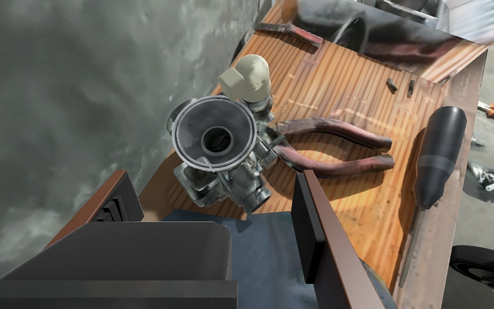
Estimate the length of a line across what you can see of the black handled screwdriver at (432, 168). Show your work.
Real size ≈ 15.1 cm
Edge pixels: (399, 280), (452, 106)
Size in the image = √((452 − 399)² + (280 − 106)²) = 182 px
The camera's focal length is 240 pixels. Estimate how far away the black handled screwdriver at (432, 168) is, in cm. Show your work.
Distance = focal length × real size ÷ size in the image = 240 × 15.1 ÷ 182 = 19.9 cm
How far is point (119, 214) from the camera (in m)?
0.091
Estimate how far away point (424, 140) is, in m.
0.206
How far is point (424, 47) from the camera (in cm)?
22.2
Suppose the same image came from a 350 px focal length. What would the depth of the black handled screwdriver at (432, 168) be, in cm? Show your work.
Distance = focal length × real size ÷ size in the image = 350 × 15.1 ÷ 182 = 29.0 cm
